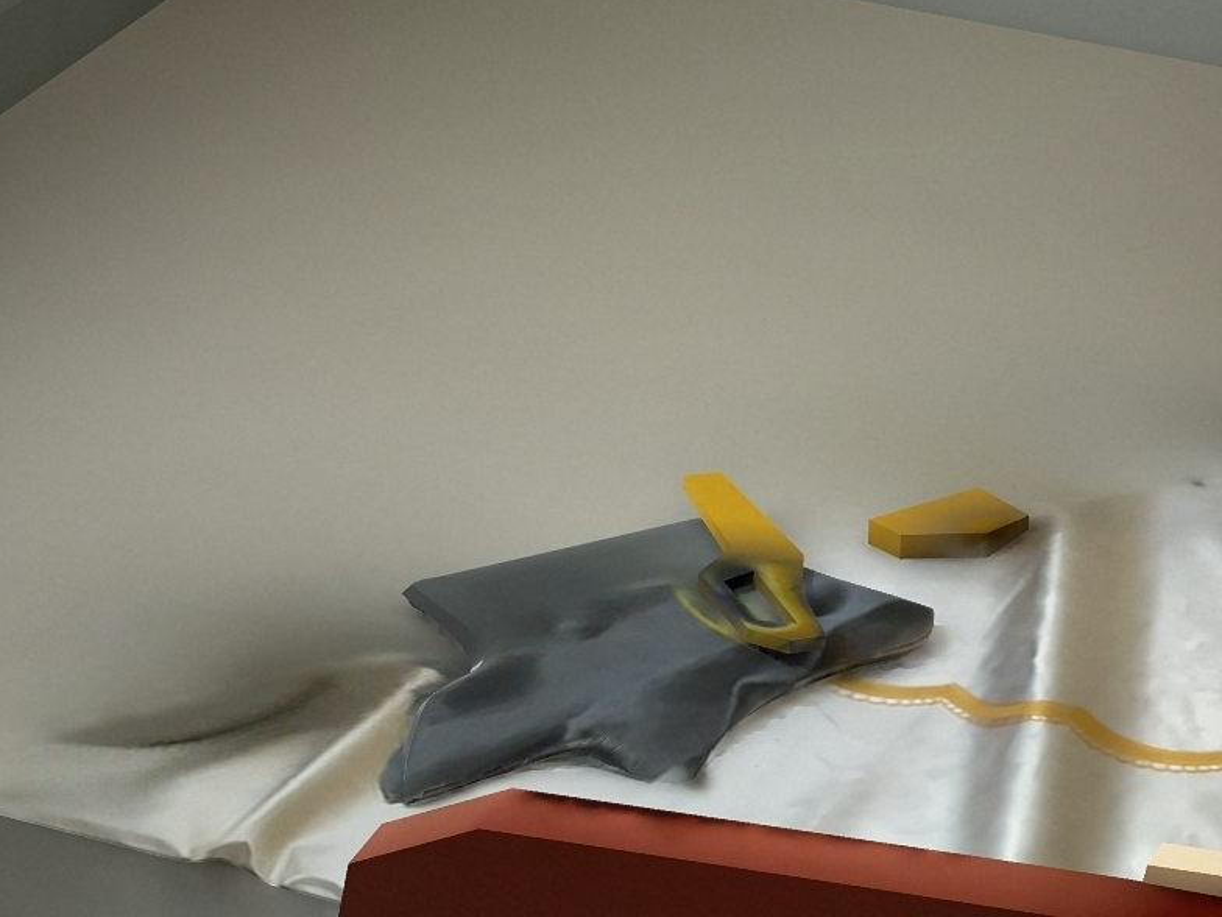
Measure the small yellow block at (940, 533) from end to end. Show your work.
Physical span ~ 6.1 cm
Endpoints: (883, 550), (1020, 511)
Span in the image = sqrt((1020 - 883)**2 + (550 - 511)**2) = 142 px
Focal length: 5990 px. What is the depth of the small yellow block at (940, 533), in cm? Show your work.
Depth = focal length * physical span / span in the image = 5990 * 6.1 / 142 = 257.3 cm
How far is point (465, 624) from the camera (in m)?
2.448
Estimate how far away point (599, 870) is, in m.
1.844
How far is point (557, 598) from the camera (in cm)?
245.3
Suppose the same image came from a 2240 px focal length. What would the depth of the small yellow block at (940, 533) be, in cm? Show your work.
Depth = focal length * physical span / span in the image = 2240 * 6.1 / 142 = 96.2 cm
